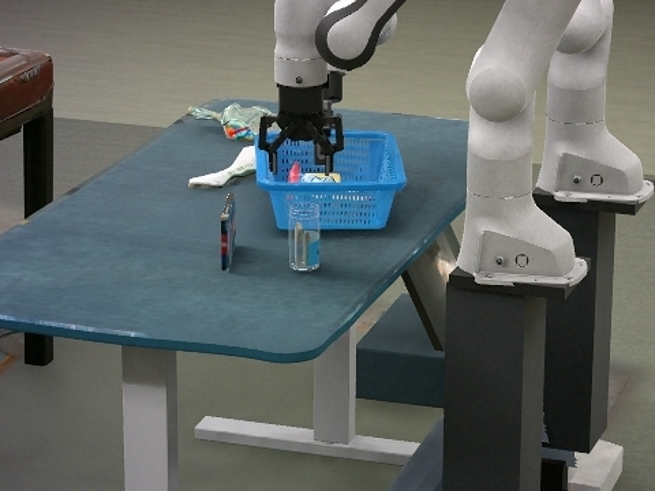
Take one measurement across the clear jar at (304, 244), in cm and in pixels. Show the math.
Real size ≈ 12.1 cm
Endpoints: (304, 201), (304, 271)
Size in pixels = 271 − 201 = 70 px
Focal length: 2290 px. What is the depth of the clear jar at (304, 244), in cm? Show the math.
Depth = focal length × real size ÷ size in pixels = 2290 × 12.1 ÷ 70 = 395.8 cm
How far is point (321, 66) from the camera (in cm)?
380.4
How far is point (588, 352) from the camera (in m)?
4.39
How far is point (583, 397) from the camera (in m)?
4.43
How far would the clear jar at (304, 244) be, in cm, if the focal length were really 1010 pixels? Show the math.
Depth = focal length × real size ÷ size in pixels = 1010 × 12.1 ÷ 70 = 174.6 cm
